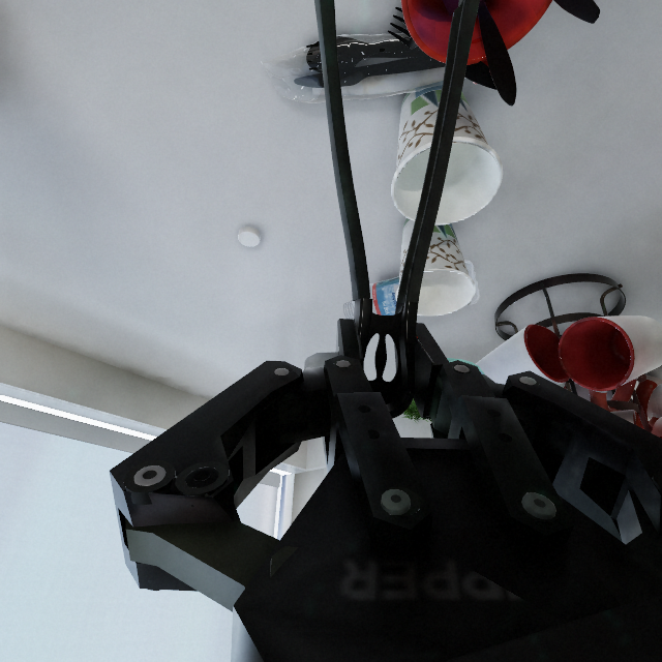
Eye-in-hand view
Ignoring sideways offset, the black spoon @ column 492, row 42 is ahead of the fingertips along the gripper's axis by 0.153 m.
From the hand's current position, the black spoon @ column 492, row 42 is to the right.
